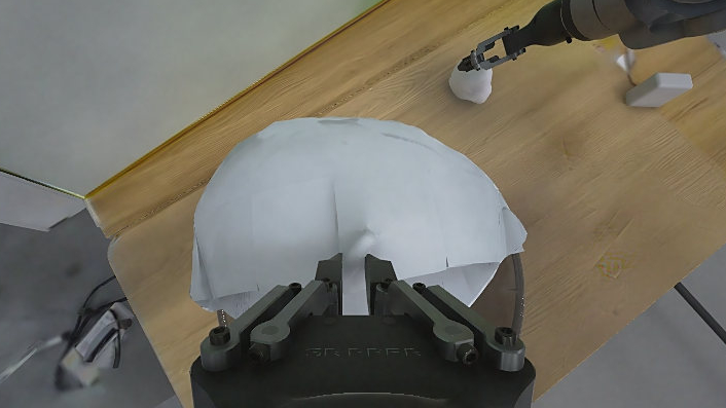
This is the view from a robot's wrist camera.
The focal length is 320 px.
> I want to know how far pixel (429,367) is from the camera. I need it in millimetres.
~85 millimetres
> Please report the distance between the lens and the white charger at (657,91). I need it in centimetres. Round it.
~59 centimetres
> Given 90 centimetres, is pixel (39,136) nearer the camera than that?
yes
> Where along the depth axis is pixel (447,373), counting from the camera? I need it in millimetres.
~83 millimetres
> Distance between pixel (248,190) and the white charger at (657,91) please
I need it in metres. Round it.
~0.72 metres
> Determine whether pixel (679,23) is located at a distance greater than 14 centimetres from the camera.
yes
